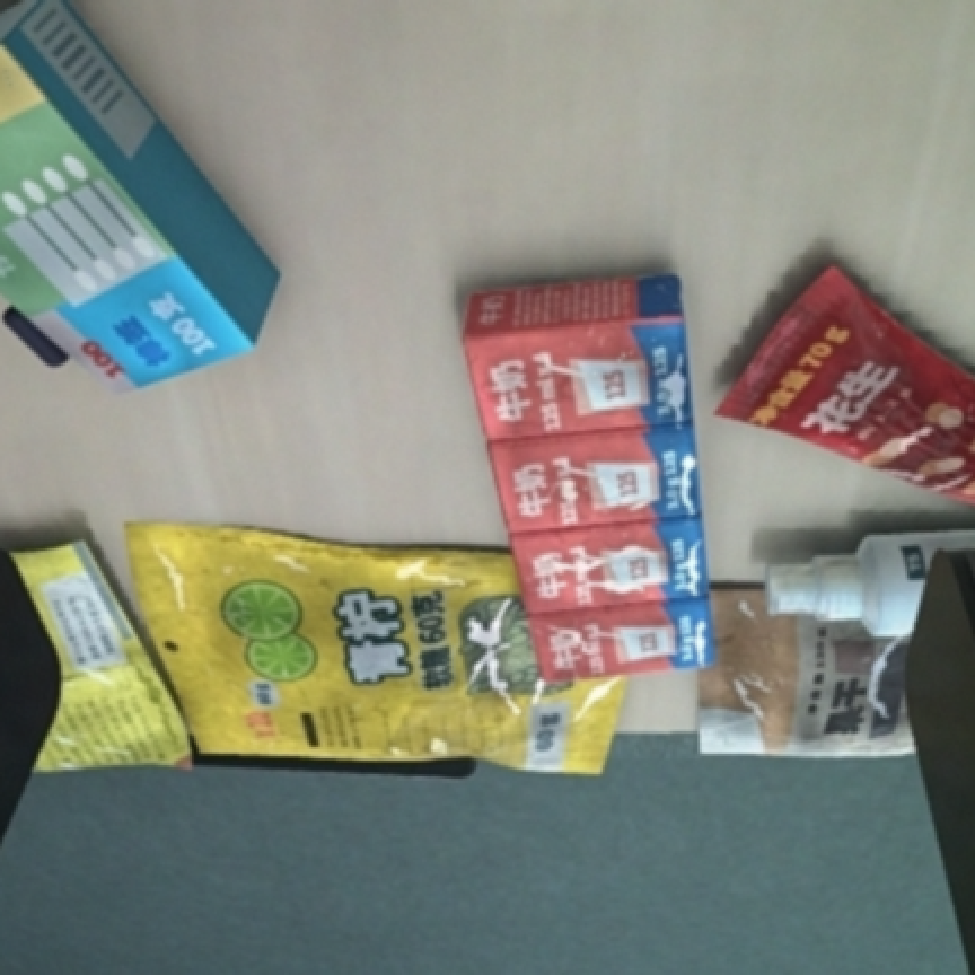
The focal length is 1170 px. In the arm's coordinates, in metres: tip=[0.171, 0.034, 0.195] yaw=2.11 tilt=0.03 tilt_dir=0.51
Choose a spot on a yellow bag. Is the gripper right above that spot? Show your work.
Yellow bag: at (375, 626)
Where the gripper would land: above the image
Error right in the image ≈ -0.097 m
Error up in the image ≈ -0.338 m
Image right, in the arm's axes = (cos(yaw), sin(yaw)) = (cos(2.11), sin(2.11)) = (-0.513, 0.858)
Image up, in the arm's axes = (-sin(yaw), cos(yaw)) = (-0.858, -0.513)
Move = error right × image right + error up × image up = -0.097 × (-0.513, 0.858) + (-0.338) × (-0.858, -0.513) = (0.340, 0.090) m
Goal = tip + move = (0.171, 0.034) + (0.340, 0.090) = (0.511, 0.124) m
Distance to move = √(0.340² + 0.090²) = 0.352 m
Lined up (within 0.02 m)? 0.352 ≥ 0.02, so no
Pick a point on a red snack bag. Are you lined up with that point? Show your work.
Red snack bag: at (933, 443)
Where the gripper would land: above the image
Error right in the image ≈ 0.140 m
Error up in the image ≈ -0.214 m
Image right, in the arm's axes = (cos(yaw), sin(yaw)) = (cos(2.11), sin(2.11)) = (-0.513, 0.858)
Image up, in the arm's axes = (-sin(yaw), cos(yaw)) = (-0.858, -0.513)
Move = error right × image right + error up × image up = 0.140 × (-0.513, 0.858) + (-0.214) × (-0.858, -0.513) = (0.112, 0.230) m
Goal = tip + move = (0.171, 0.034) + (0.112, 0.230) = (0.283, 0.264) m
Distance to move = √(0.112² + 0.230²) = 0.256 m
Lined up (within 0.02 m)? 0.256 ≥ 0.02, so no
